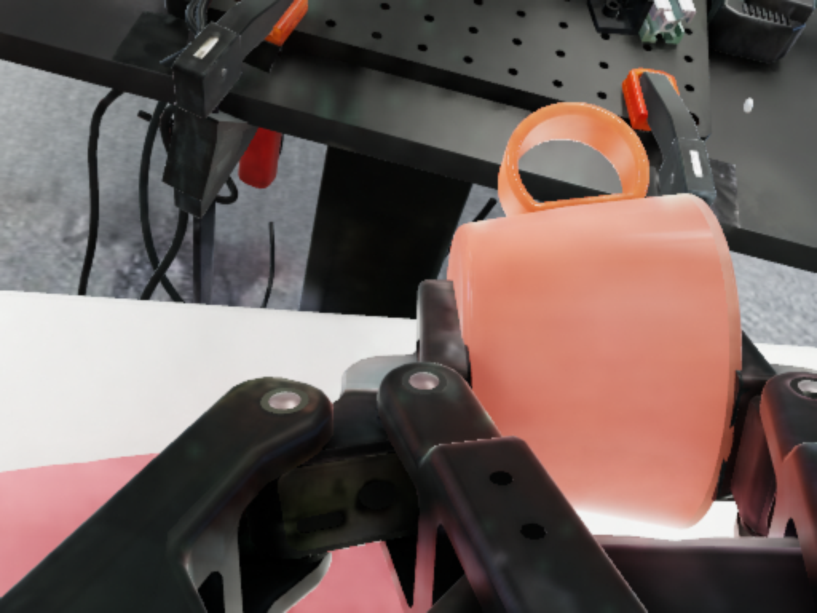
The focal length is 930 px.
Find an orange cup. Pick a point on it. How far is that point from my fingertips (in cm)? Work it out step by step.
Where the fingertips would meet: pixel (554, 329), depth ≈ 17.3 cm
Orange cup: pixel (621, 337), depth ≈ 13.8 cm
Forward = object depth - fingertip depth = 13.8 - 17.3 = -3.5 cm
Right of the fingertips ≈ 0.5 cm
Down from the fingertips ≈ 0.0 cm
Distance = sqrt(forward^2 + right^2 + down^2) = sqrt((-3.5)^2 + 0.5^2 + 0.0^2) = 3.5 cm
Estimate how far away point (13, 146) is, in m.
1.374
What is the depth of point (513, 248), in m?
0.148
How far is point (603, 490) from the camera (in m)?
0.147
